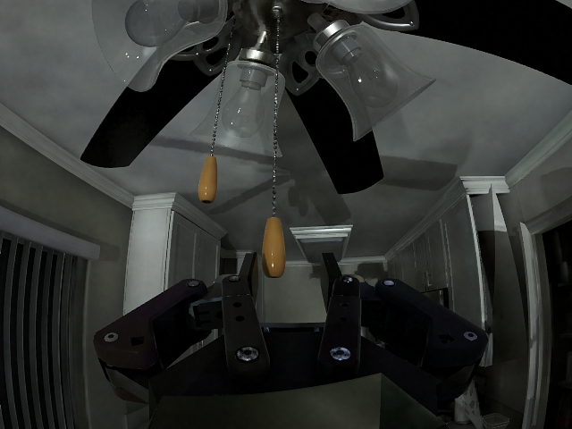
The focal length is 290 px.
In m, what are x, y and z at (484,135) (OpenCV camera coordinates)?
(0.856, -0.340, 1.007)

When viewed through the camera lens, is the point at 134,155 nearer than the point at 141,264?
Yes

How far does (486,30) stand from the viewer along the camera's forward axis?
0.977 ft

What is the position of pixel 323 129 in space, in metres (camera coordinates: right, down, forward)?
(0.077, -0.177, 0.580)

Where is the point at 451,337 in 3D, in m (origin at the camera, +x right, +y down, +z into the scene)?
(0.055, 0.041, 0.079)

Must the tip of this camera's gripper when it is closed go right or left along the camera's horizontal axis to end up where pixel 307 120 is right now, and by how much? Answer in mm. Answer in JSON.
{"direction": "right", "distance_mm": 41}

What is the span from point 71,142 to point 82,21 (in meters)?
0.716

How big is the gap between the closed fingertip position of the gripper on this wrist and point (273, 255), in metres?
0.019

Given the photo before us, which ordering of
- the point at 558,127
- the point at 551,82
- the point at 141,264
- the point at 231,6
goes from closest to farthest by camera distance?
1. the point at 231,6
2. the point at 551,82
3. the point at 558,127
4. the point at 141,264

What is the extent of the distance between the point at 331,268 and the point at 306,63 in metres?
0.382

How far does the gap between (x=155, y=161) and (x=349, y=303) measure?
1.363 m

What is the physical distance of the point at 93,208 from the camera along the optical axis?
52.97 inches

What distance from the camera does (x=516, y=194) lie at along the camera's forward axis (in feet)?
4.303

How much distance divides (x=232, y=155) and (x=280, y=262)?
3.685 feet

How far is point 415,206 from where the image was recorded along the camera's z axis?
187.1 centimetres

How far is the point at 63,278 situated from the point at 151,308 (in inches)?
60.53

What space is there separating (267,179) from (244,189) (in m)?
0.198

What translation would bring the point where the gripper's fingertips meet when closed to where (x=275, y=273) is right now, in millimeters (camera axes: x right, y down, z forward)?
(-9, 6, 12)

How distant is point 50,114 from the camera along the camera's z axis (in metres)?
0.829

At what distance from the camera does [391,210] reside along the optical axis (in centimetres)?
196.4

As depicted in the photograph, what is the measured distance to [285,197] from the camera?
174.1 centimetres

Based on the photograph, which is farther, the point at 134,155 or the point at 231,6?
the point at 134,155

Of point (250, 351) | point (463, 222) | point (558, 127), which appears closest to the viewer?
point (250, 351)

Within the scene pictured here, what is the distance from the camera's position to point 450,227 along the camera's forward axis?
5.526ft

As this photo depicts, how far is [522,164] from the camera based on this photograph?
1172 millimetres

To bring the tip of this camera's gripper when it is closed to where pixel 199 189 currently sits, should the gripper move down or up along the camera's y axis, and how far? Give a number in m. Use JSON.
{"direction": "up", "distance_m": 0.053}

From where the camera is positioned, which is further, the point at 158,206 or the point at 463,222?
the point at 158,206
